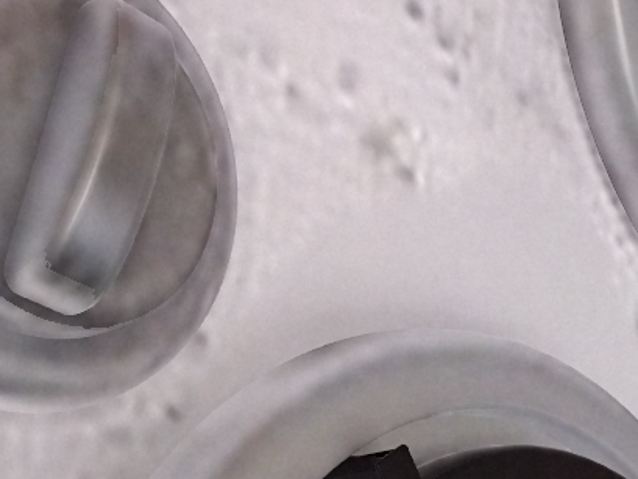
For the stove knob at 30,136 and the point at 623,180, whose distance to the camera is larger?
It would be the point at 623,180.
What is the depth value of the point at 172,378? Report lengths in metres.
About 0.170 m.
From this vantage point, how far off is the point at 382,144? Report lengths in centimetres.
Somewhere near 20.1 cm.
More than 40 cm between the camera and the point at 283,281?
Nope.
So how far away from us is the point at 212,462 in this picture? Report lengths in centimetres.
Maybe 16.3 cm.
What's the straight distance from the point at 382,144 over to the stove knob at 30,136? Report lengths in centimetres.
About 6.5 cm.
